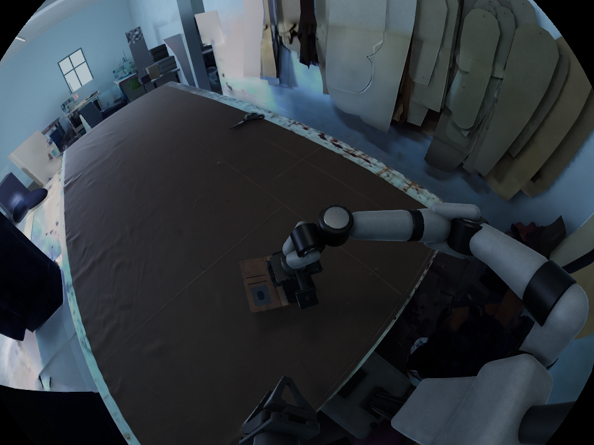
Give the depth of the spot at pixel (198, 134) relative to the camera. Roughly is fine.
Roughly 126 centimetres.
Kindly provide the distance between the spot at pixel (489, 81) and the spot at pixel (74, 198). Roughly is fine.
Roughly 262 centimetres.
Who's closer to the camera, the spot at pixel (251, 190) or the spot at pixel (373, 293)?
The spot at pixel (373, 293).
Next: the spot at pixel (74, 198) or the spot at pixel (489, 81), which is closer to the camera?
The spot at pixel (489, 81).
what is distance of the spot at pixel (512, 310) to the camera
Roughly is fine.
Roughly 85 centimetres.
